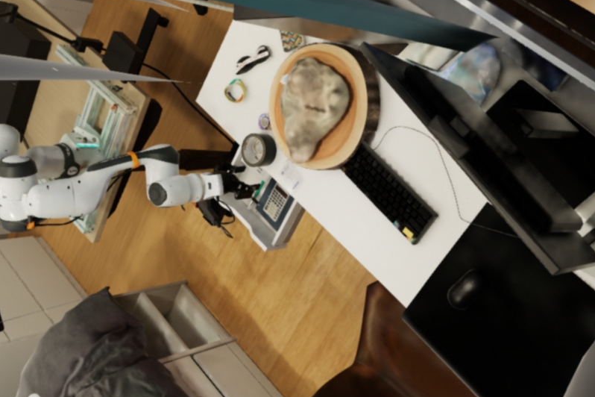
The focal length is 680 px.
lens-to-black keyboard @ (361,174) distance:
1.77 m.
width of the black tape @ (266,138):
0.11 m.
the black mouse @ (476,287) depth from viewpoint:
1.58 m.
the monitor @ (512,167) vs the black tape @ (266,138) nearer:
The monitor.
